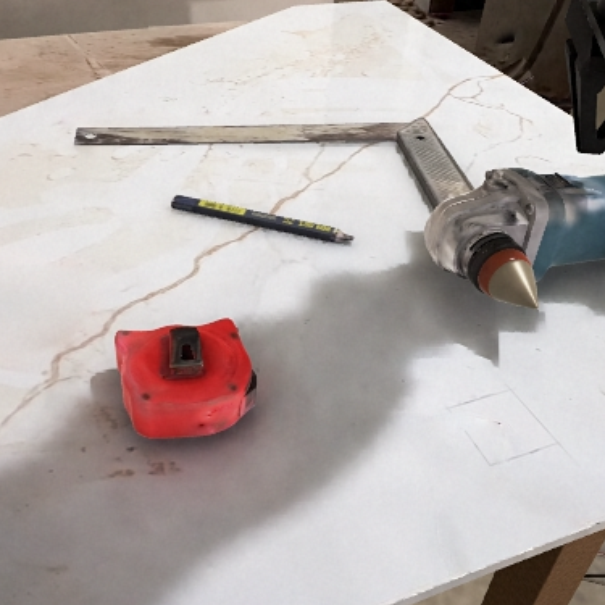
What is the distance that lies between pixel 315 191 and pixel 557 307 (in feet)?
0.73

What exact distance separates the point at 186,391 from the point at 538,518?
19.3 cm

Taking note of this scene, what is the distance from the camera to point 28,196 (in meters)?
0.58

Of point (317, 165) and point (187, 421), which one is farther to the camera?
point (317, 165)

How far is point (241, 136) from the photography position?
2.260ft

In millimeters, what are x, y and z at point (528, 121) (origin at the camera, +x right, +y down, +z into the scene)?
(237, -190, 767)

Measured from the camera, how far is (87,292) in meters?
0.49

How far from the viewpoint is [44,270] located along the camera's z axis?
0.51m

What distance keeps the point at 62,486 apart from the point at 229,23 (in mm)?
781

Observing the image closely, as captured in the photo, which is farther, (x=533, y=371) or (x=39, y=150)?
(x=39, y=150)

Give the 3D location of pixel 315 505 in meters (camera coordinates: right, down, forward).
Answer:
(0.007, 0.104, 0.373)

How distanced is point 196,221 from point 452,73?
44.2cm

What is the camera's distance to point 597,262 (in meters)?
0.57

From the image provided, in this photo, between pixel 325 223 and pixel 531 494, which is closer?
pixel 531 494

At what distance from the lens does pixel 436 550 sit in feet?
1.18

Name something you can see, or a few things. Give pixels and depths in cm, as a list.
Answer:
- metal try square (439, 170): 64.7 cm
- red tape measure (163, 384): 38.3 cm

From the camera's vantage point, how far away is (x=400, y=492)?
0.38 meters

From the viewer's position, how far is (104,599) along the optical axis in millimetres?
326
